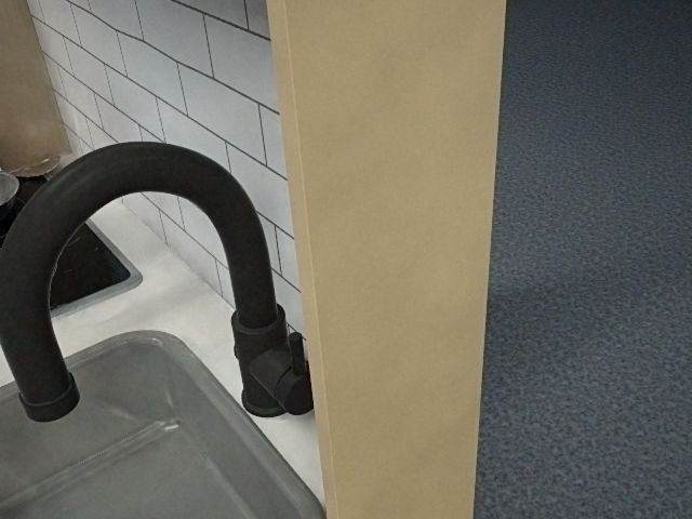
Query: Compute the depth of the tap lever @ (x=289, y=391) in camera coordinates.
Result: Depth: 39.5 cm.
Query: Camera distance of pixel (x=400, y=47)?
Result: It's 20.5 cm away.
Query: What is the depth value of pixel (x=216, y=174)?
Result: I'd estimate 35.1 cm.
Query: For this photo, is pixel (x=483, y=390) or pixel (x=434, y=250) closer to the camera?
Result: pixel (x=434, y=250)
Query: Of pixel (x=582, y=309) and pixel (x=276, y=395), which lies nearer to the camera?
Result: Pixel (x=276, y=395) sits closer.
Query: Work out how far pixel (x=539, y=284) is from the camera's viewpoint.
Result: The depth is 159.5 cm.
